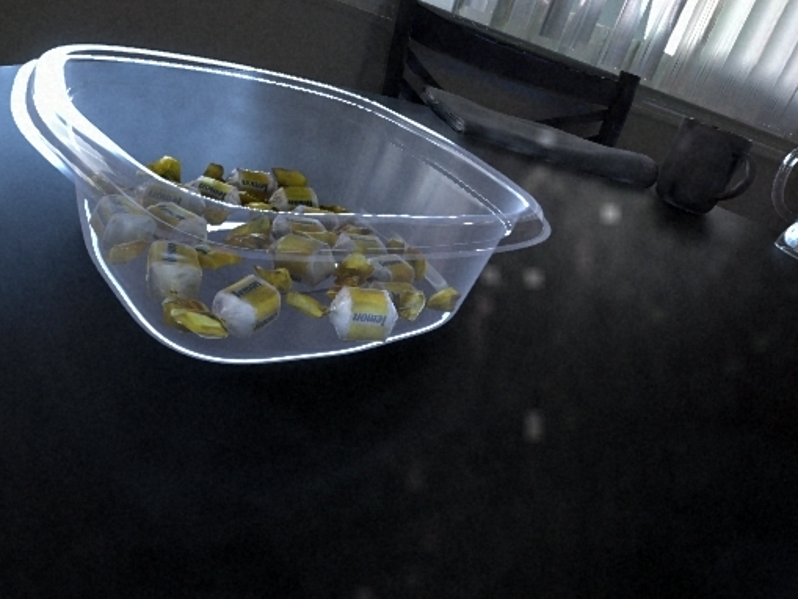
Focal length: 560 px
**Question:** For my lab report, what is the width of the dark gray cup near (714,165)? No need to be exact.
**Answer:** approximately 11 cm

